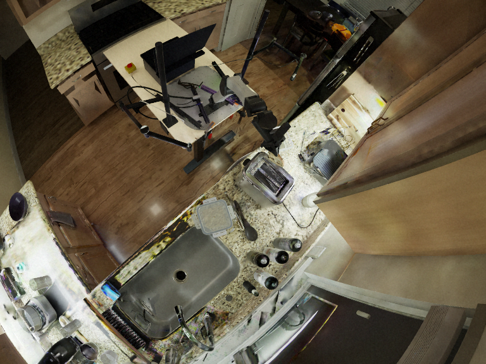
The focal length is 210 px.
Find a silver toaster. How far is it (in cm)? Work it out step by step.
Position in the image: (258, 186)
Endpoints: (243, 162), (285, 198)
Span in pixels = sqrt((285 - 243)^2 + (198 - 162)^2) = 55 px
Real span: about 28.9 cm
Depth = focal length * real span / span in pixels = 210 * 28.9 / 55 = 110.3 cm
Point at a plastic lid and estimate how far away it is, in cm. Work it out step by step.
Position in the image: (219, 213)
Endpoints: (198, 205), (229, 228)
Span in pixels = sqrt((229 - 198)^2 + (228 - 205)^2) = 39 px
Real span: about 21.3 cm
Depth = focal length * real span / span in pixels = 210 * 21.3 / 39 = 114.7 cm
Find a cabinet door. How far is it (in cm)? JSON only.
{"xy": [462, 112], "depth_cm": 25.8}
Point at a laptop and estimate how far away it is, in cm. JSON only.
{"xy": [176, 47], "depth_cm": 105.9}
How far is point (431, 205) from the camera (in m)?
0.349
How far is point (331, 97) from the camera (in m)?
1.384
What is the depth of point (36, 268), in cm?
79.6
